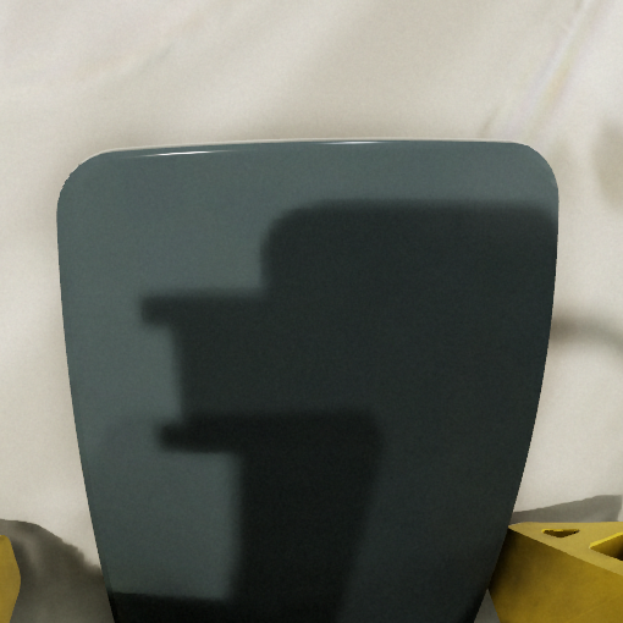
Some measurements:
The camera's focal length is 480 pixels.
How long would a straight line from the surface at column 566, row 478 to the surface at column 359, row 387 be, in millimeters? The distance separating the surface at column 566, row 478 and the surface at column 359, row 387 is roughly 63 millimeters.
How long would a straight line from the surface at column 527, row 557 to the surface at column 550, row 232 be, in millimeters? The distance separating the surface at column 527, row 557 and the surface at column 550, row 232 is roughly 57 millimeters.
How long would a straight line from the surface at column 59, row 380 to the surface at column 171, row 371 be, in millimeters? The distance separating the surface at column 59, row 380 and the surface at column 171, row 371 is roughly 26 millimeters.
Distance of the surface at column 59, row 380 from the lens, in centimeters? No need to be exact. In camera coordinates, the surface at column 59, row 380 has a depth of 7 centimeters.
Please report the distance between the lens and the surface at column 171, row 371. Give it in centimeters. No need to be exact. The estimated depth of the surface at column 171, row 371 from the camera is 6 centimeters.
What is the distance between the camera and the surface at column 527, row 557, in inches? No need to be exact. The surface at column 527, row 557 sits 3 inches from the camera.
